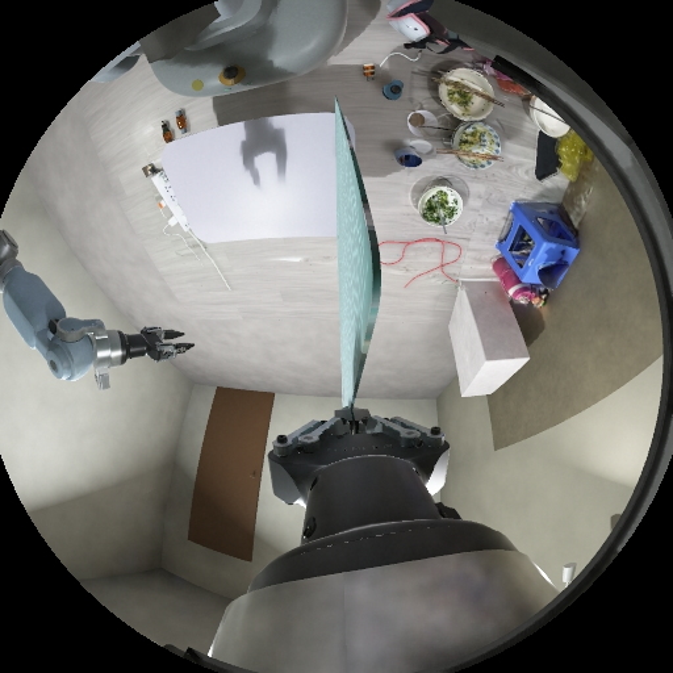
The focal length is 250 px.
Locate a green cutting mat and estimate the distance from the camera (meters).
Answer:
[370, 237], 0.063 meters

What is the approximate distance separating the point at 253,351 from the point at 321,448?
2.002 meters

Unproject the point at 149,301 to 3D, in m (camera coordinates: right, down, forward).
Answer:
(-1.453, -0.270, 1.506)

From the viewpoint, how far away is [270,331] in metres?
1.726

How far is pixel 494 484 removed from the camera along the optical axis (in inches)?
45.42

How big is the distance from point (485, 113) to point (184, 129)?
1.088 m

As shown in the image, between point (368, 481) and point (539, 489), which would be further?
point (539, 489)

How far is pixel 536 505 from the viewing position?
2.350ft

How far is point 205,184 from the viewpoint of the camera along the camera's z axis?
56.7 centimetres

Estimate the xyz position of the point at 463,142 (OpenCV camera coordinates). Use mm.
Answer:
(456, -697, 603)

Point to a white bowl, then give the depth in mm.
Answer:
[468,112], 497 mm

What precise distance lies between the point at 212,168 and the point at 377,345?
1503 mm

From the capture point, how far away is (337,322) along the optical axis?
158.2cm

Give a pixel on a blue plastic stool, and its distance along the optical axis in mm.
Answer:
[548,246], 648 mm

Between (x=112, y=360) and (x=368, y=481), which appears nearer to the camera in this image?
(x=368, y=481)

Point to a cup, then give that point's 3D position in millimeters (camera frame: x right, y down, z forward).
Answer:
(416, 116), at (271, -749, 566)

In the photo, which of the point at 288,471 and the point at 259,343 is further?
the point at 259,343

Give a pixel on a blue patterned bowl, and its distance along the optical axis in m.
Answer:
(493, 141), 0.551 m

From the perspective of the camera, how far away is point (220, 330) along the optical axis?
5.785 ft

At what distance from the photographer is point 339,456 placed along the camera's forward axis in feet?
0.352

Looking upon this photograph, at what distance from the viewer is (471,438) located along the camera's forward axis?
1629mm

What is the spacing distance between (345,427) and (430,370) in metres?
2.068
